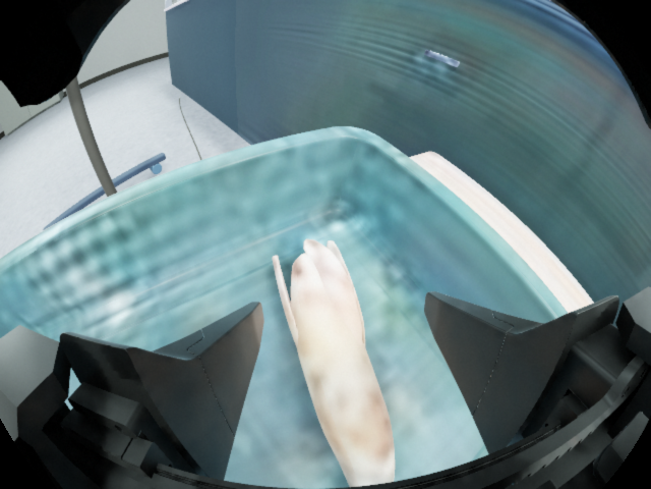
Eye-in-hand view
**Question:** pixel (x=316, y=159) further from lens than pixel (x=490, y=216)
Answer in JSON.
**Answer:** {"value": false}

**Question:** Please report the distance between the lens and pixel (x=246, y=330). Give it in cm. Answer in JSON.
**Answer:** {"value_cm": 8.4}

**Question:** Find the distance between pixel (x=374, y=325) and the camera. Give it in cm. Answer in JSON.
**Answer:** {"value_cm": 15.1}

**Question:** quick q: pixel (x=442, y=384) farther from cam than pixel (x=387, y=436)? Answer in JSON.
**Answer:** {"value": true}

**Question:** How long would a straight line from pixel (x=246, y=330) to pixel (x=316, y=159) be? Give it in cm. Answer in JSON.
**Answer:** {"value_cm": 12.5}

**Question:** the depth at pixel (x=56, y=278)? Give it in cm. Answer in JSON.
**Answer:** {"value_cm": 9.2}

